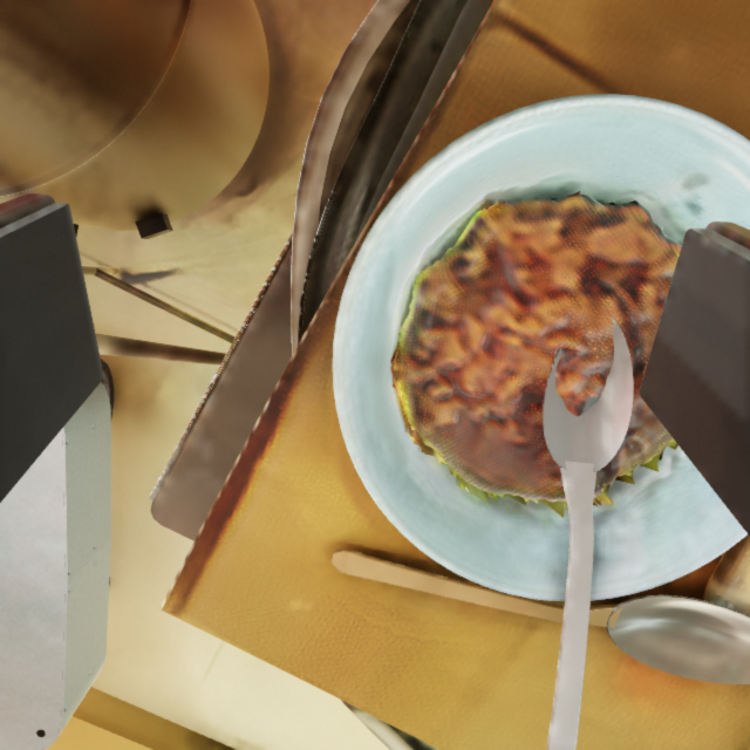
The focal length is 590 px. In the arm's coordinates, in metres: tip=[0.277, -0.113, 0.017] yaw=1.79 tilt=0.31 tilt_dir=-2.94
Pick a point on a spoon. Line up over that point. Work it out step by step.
Spoon: at (566, 443)
Spot straight below the gripper: (371, 284)
Error right in the image ≈ 0.080 m
Error up in the image ≈ -0.060 m
Image right, in the arm's axes = (cos(yaw), sin(yaw)) = (cos(1.79), sin(1.79)) = (-0.217, 0.976)
Image up, in the arm's axes = (-sin(yaw), cos(yaw)) = (-0.976, -0.217)
Move = error right * image right + error up * image up = 0.080 * (-0.217, 0.976) + (-0.060) * (-0.976, -0.217) = (0.041, 0.091) m
Target = tip + move = (0.277, -0.113) + (0.041, 0.091) = (0.318, -0.022) m
Distance to move = sqrt(0.041^2 + 0.091^2) = 0.100 m
Already lined up (within 0.02 m)? 0.100 >= 0.02, so no
